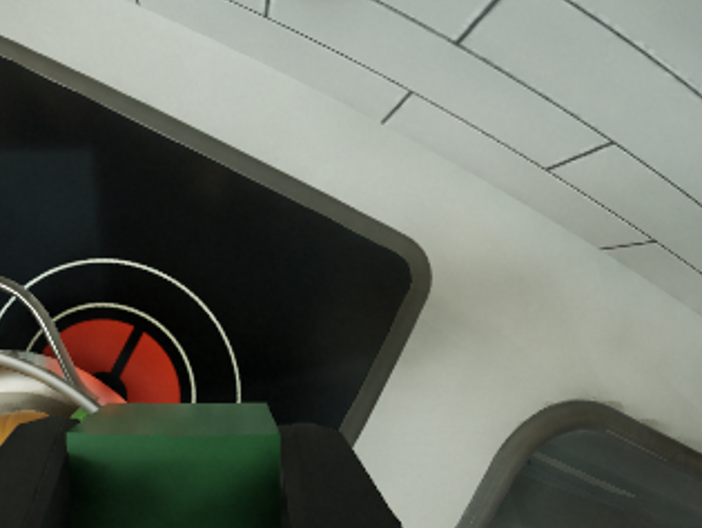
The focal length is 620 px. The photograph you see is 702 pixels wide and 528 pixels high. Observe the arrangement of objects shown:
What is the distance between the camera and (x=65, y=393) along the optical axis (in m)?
0.138

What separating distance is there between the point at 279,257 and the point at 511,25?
10.9 centimetres

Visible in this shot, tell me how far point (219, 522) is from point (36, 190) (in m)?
0.141

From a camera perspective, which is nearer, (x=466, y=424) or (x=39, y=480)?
(x=39, y=480)

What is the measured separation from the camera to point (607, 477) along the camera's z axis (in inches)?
11.26

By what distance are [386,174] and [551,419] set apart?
0.108 meters

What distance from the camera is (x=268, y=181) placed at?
7.99 inches

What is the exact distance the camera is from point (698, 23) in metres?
0.095

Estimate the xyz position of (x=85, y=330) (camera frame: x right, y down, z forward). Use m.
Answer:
(-0.086, 0.023, 0.188)

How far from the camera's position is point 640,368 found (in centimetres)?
23.3

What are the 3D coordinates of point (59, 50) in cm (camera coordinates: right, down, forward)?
(-10.3, -7.7, 19.3)

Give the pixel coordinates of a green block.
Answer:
(172, 502)

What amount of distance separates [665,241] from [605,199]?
2.9 cm

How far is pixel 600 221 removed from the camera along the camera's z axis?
20.5 centimetres

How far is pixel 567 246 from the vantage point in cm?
22.8

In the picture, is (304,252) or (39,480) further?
(304,252)

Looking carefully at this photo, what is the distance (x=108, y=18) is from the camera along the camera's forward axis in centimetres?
19.8
